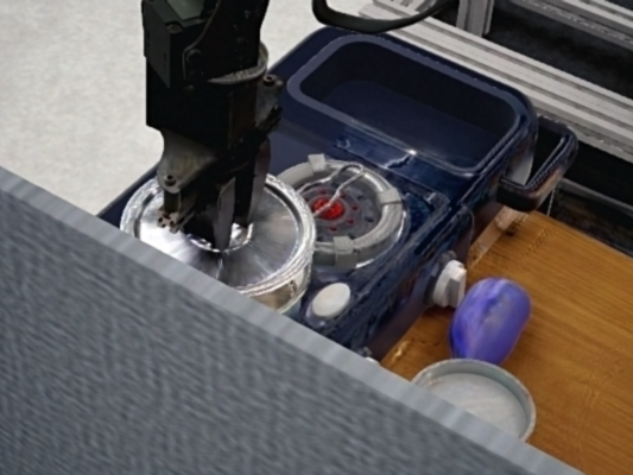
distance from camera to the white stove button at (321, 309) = 80 centimeters
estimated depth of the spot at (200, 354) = 45 centimeters
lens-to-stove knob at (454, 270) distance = 85 centimeters
